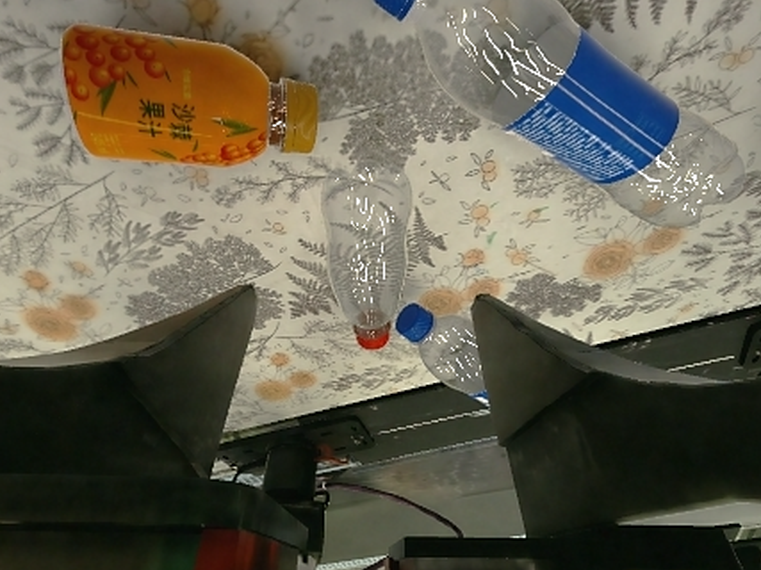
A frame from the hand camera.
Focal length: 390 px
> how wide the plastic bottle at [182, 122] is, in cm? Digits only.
6.2
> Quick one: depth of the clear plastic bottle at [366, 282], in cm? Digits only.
25.8
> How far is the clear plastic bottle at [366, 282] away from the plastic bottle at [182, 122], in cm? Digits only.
14.0
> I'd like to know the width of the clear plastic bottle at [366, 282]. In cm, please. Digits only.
5.3
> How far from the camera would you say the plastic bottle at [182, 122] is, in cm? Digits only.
18.8
